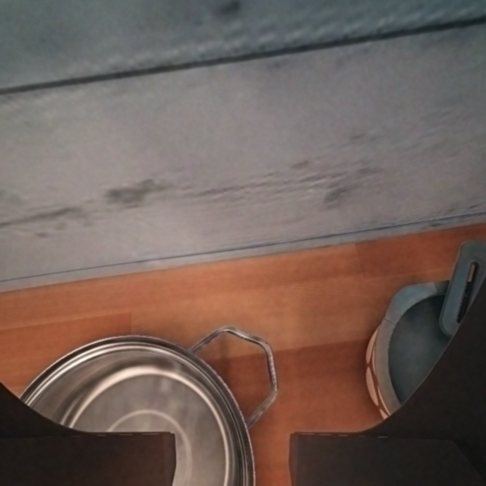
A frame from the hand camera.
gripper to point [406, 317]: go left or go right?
Right.
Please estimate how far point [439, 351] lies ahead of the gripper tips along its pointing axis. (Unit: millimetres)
35mm.
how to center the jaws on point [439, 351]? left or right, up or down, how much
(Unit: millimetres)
79mm to the right; 11mm up.
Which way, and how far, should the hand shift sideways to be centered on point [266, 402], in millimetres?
12mm to the right.
